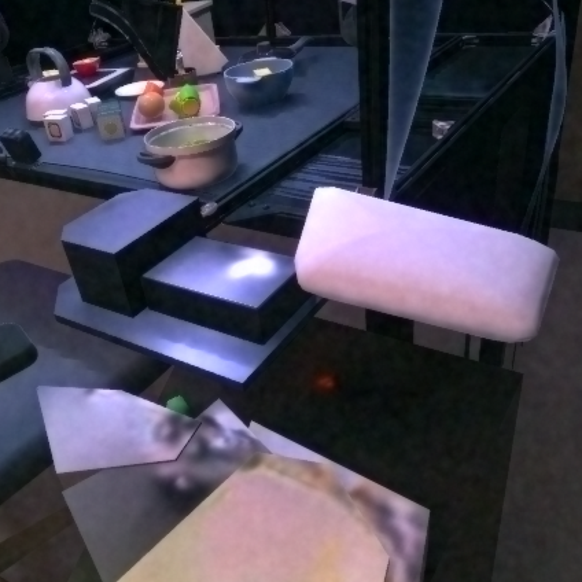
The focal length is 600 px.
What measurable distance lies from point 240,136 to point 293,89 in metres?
0.236

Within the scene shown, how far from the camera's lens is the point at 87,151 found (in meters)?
0.915

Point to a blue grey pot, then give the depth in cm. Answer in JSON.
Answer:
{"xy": [243, 81], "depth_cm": 95.4}

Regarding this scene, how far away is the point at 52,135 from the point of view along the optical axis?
0.974m

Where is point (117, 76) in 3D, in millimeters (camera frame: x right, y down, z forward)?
(-353, -436, 1198)

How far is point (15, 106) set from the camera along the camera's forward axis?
1.217 m

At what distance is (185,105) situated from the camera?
968 mm

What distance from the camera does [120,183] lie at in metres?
0.790

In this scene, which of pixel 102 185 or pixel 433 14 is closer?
pixel 433 14

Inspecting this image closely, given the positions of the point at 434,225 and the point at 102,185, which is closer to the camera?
the point at 434,225

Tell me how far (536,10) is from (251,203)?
0.776 metres

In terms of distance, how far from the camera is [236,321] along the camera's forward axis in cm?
42.4

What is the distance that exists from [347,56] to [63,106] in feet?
1.874

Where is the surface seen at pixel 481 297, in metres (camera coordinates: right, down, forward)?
(0.032, 0.001, 0.105)

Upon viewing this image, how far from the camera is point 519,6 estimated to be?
1134 mm

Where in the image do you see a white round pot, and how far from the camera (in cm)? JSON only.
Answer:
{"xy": [168, 172], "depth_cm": 72.6}

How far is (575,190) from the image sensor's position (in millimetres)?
2000

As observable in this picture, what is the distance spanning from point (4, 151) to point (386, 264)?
100.6 centimetres

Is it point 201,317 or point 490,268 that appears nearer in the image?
point 490,268
